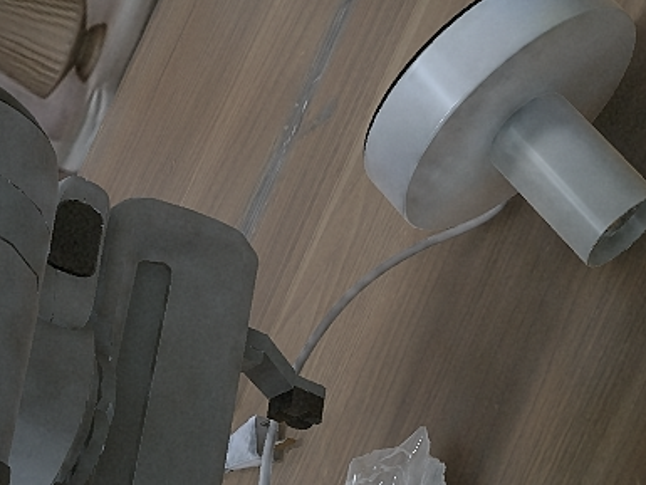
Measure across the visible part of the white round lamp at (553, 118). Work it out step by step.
Real span ≈ 11.1 cm
Endpoints: (443, 229), (635, 37)
Span in the image = √((635 - 443)² + (229 - 37)²) = 272 px
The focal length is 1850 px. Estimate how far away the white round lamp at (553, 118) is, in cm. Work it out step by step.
Depth = focal length × real span / span in the image = 1850 × 11.1 / 272 = 75.5 cm
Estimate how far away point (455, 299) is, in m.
0.822
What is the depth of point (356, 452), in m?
0.841
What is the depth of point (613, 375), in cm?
71.2
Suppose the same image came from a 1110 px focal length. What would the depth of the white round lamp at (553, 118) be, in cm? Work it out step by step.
Depth = focal length × real span / span in the image = 1110 × 11.1 / 272 = 45.3 cm
